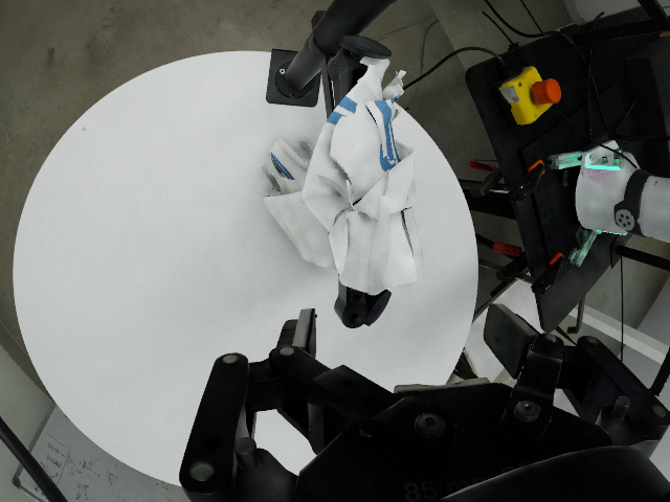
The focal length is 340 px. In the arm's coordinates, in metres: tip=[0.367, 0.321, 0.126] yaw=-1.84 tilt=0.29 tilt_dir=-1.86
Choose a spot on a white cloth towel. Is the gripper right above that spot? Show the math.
White cloth towel: pixel (352, 164)
Spot straight below the gripper: (351, 269)
Error right in the picture ≈ 0.003 m
Error up in the picture ≈ 0.073 m
Picture right, in the arm's axes = (cos(yaw), sin(yaw)) = (cos(-1.84), sin(-1.84)) = (-0.266, -0.964)
Picture up, in the arm's axes = (-sin(yaw), cos(yaw)) = (0.964, -0.266)
Move = error right × picture right + error up × picture up = 0.003 × (-0.266, -0.964) + 0.073 × (0.964, -0.266) = (0.070, -0.022) m
Goal = tip + move = (0.367, 0.321) + (0.070, -0.022) = (0.437, 0.299) m
Length of the move = √(0.070² + (-0.022)²) = 0.073 m
Lined up (within 0.02 m)? 0.073 ≥ 0.02, so no
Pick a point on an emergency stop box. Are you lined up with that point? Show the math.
Emergency stop box: pixel (508, 94)
Spot straight below the gripper: (351, 269)
Error right in the picture ≈ 0.316 m
Error up in the picture ≈ 0.195 m
Picture right, in the arm's axes = (cos(yaw), sin(yaw)) = (cos(-1.84), sin(-1.84)) = (-0.266, -0.964)
Picture up, in the arm's axes = (-sin(yaw), cos(yaw)) = (0.964, -0.266)
Move = error right × picture right + error up × picture up = 0.316 × (-0.266, -0.964) + 0.195 × (0.964, -0.266) = (0.104, -0.356) m
Goal = tip + move = (0.367, 0.321) + (0.104, -0.356) = (0.471, -0.035) m
Length of the move = √(0.104² + (-0.356)²) = 0.371 m
Lined up (within 0.02 m)? 0.371 ≥ 0.02, so no
